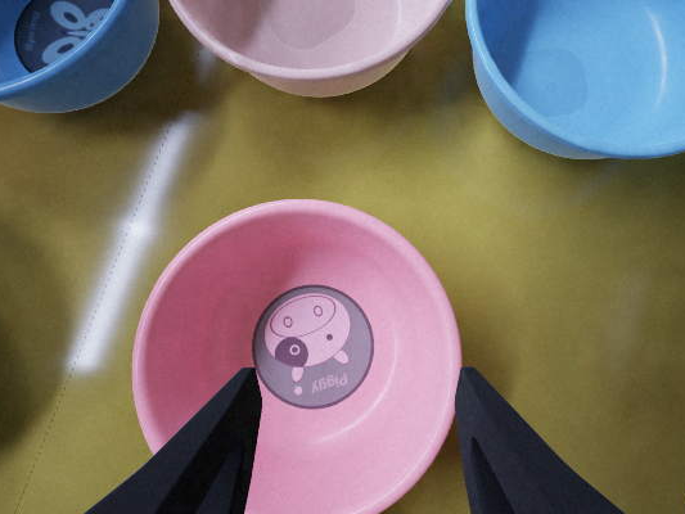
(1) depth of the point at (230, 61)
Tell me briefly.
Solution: Around 40.8 cm.
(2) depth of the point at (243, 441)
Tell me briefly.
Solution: Around 8.2 cm.
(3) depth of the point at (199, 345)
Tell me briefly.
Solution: Around 45.9 cm.
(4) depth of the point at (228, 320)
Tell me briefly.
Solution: Around 49.0 cm.
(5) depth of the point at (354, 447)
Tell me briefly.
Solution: Around 44.5 cm.
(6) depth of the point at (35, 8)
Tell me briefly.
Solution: Around 56.7 cm.
